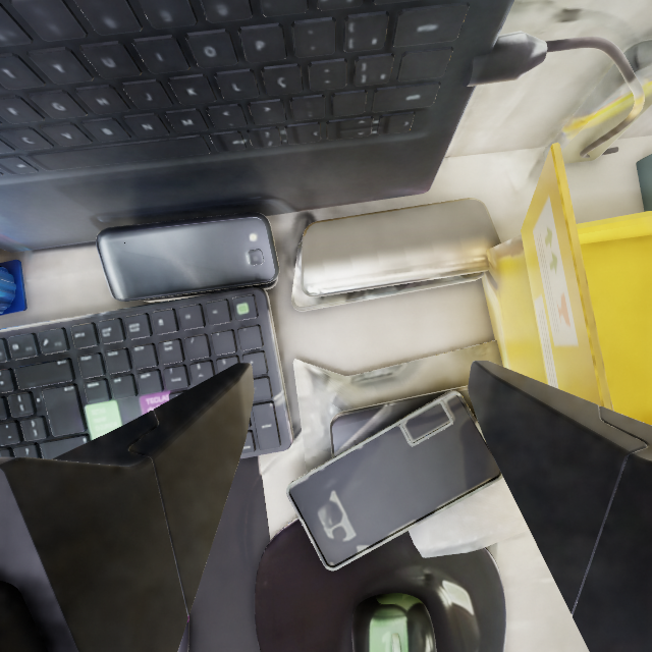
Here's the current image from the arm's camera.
Query: I want to point straight at the black phone back cover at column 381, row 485. In my camera view, up or down?
Result: In the picture, down.
Query: What left/right and up/down correction puts the point at column 402, row 253 dead ahead of the jaws?
Result: Roughly 1.8 inches right and 0.0 inches up.
Query: In the wrist image, what vertical offset does the point at column 126, row 243 have from the end effector's pointing axis?
Result: That's 0.4 inches up, gripper frame.
